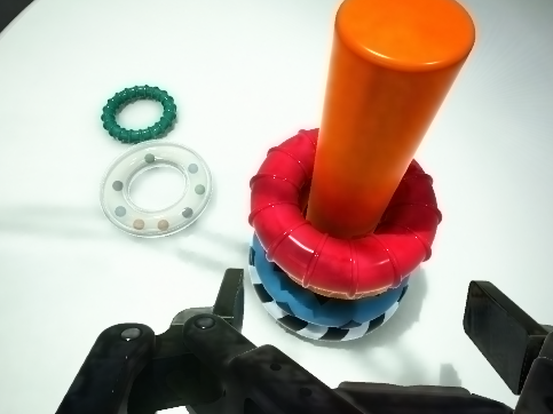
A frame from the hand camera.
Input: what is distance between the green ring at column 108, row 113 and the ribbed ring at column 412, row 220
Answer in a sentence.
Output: distance from the green ring at column 108, row 113 to the ribbed ring at column 412, row 220 is roughly 26.7 cm
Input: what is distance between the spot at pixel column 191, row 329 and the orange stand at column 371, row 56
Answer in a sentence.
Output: distance from the spot at pixel column 191, row 329 to the orange stand at column 371, row 56 is roughly 8.8 cm
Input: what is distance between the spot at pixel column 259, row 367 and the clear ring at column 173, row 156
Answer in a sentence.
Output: distance from the spot at pixel column 259, row 367 to the clear ring at column 173, row 156 is roughly 24.0 cm
